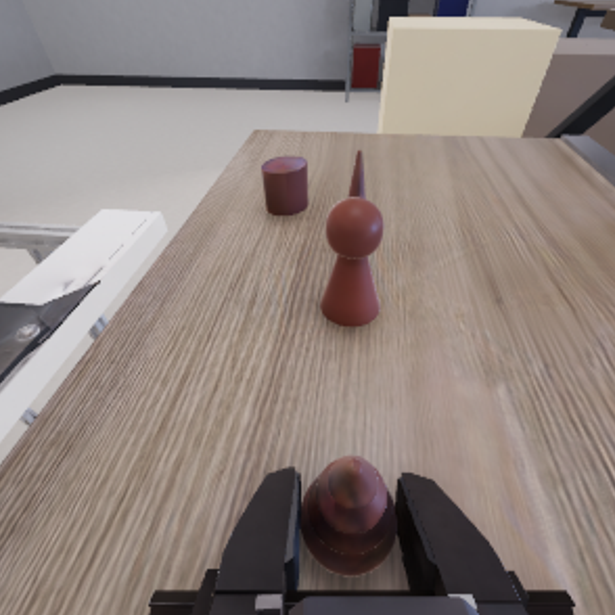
The large red pawn near x=352, y=239 — how much sideways and how much up or down to line up, in centimeters? No need to be exact. right: 1 centimeter / up: 9 centimeters
The dark red cylinder near x=289, y=195 — how much sideways and how much up or down to line up, in centimeters? No need to be exact. left: 4 centimeters / up: 12 centimeters
Say the depth of the large red pawn near x=352, y=239. I need it in centimeters. No need to be exact. 17 centimeters
Forward gap along the approach axis between gripper tips and the dark red cylinder near x=289, y=195, in centimeters? No need to be exact. 21 centimeters
